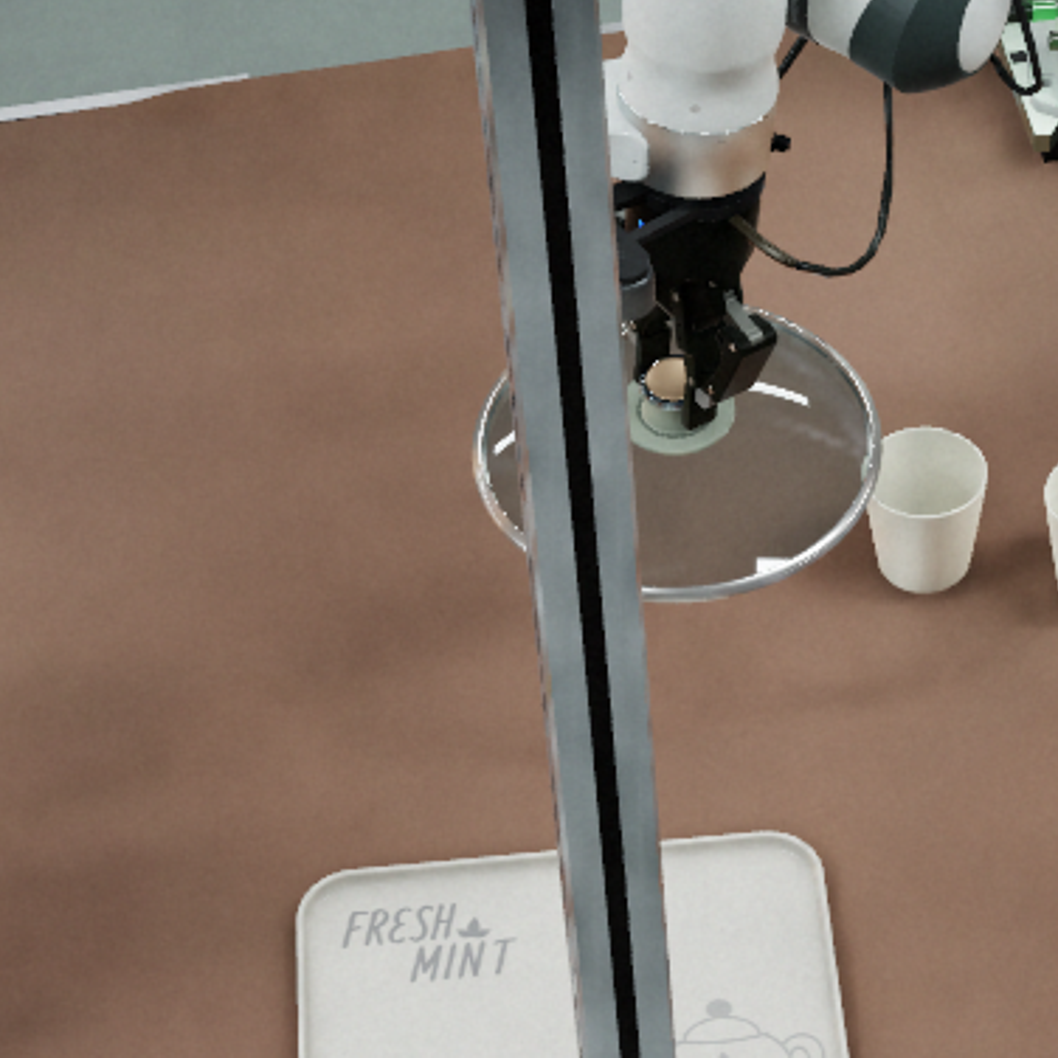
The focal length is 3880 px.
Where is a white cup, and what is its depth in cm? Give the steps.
Location: (944, 482)
Endpoints: (906, 590), (942, 428)
Size in the image = sqrt((942 - 906)^2 + (590 - 428)^2) = 166 px
Actual size ≈ 10.4 cm
Distance = focal length * actual size / size in the image = 3880 * 10.4 / 166 = 243.1 cm
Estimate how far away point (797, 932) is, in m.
2.229
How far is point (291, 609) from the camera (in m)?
2.425
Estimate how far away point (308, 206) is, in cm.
269.1
